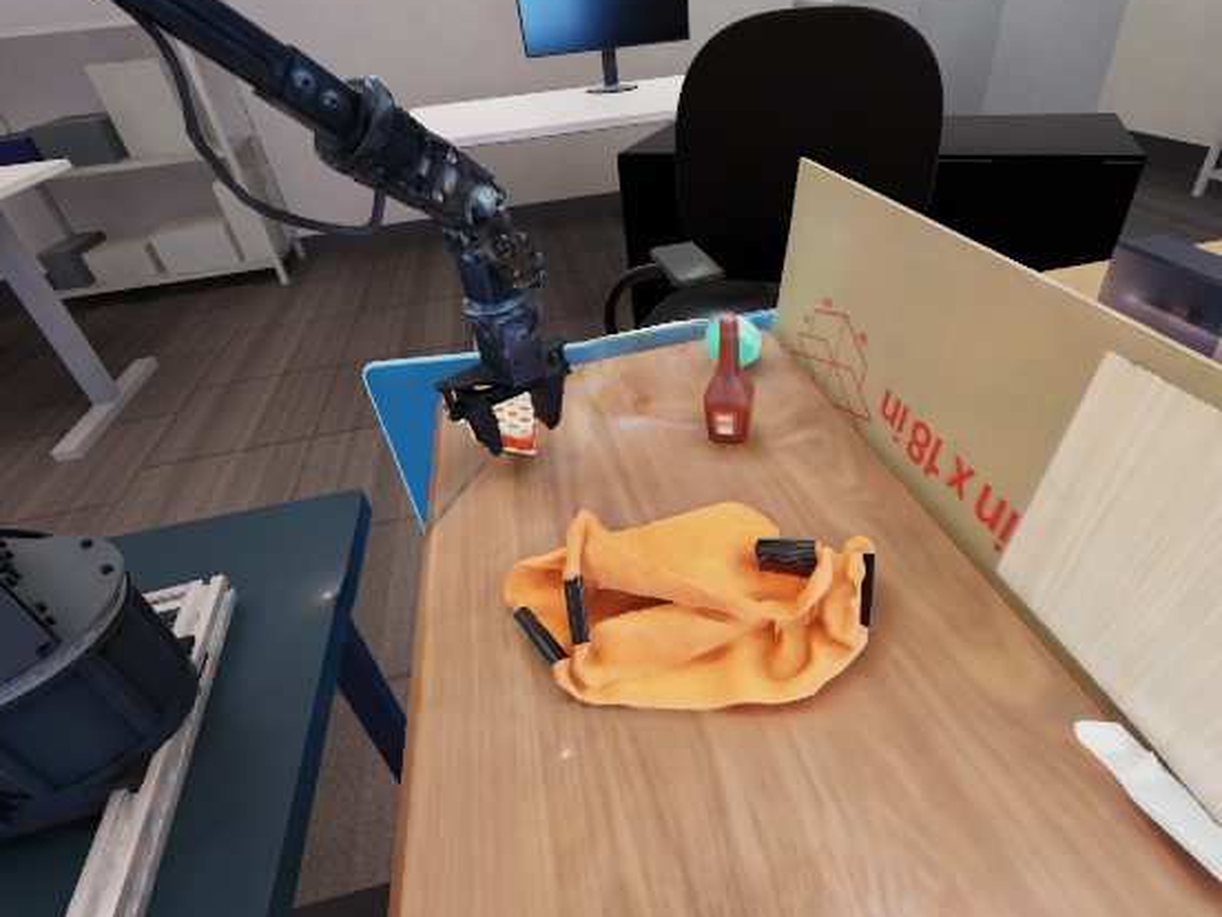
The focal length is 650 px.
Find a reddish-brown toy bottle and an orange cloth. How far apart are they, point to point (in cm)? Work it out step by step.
Reddish-brown toy bottle: at (722, 395), depth ~ 49.1 cm
Orange cloth: at (800, 603), depth ~ 34.8 cm
Gap across the image ~ 12.9 cm
Depth gap = 49.1 - 34.8 = 14.3 cm
Distance = sqrt(gap across the image**2 + depth gap**2) = sqrt(12.9**2 + 14.3**2) = 19.3 cm
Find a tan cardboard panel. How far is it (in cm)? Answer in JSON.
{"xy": [1196, 532], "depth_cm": 26.6}
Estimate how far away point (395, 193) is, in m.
0.361
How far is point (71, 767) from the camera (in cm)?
29.2
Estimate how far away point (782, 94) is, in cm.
116.0
